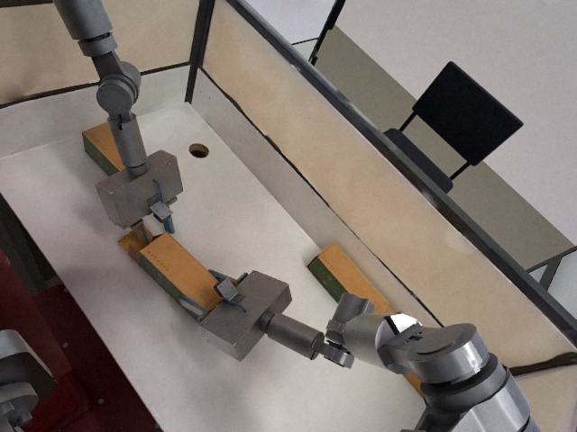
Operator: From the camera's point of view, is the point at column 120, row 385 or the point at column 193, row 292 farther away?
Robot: Of the point at column 193, row 292 and the point at column 120, row 385, the camera is farther from the point at column 120, row 385.
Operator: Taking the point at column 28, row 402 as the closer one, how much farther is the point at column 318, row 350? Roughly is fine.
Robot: How much farther the point at column 318, row 350 is than the point at column 28, row 402 from the camera: 30 cm.
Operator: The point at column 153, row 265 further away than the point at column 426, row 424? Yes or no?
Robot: yes
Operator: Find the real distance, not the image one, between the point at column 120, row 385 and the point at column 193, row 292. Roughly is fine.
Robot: The point at column 193, row 292 lies at a distance from the point at column 120, row 385 of about 50 cm.
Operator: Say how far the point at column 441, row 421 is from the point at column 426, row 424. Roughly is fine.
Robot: From the point at column 441, row 421 to the point at column 426, row 424 it is 1 cm.
